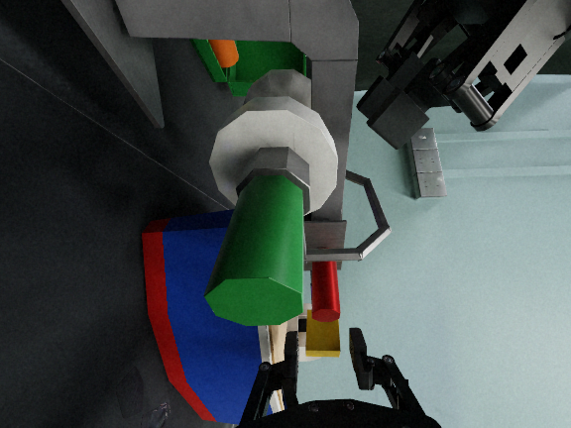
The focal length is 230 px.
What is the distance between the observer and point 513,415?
0.532m

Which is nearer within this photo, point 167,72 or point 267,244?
point 267,244

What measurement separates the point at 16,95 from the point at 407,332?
0.796m

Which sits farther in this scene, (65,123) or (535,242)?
(535,242)

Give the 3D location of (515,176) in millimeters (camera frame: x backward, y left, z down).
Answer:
(-698, -800, -128)

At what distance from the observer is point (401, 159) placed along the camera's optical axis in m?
0.772

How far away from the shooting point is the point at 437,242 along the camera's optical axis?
0.678 meters

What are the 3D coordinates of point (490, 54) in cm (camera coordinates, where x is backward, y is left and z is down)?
(-5.5, -5.5, -4.2)

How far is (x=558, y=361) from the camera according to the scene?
545 millimetres

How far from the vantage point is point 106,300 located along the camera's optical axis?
139mm

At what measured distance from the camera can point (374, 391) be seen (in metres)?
0.597

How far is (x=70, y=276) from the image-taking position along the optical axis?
0.121m

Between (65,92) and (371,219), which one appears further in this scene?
(371,219)

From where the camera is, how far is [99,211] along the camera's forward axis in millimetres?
137

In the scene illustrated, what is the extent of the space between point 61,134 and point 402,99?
0.151 meters

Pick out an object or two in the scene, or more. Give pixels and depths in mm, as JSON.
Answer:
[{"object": "white faceted disc", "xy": [267, 115], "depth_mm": 76}, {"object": "red pin", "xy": [320, 287], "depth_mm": 132}]

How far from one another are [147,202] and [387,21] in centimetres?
92.0

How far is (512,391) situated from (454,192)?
576 millimetres
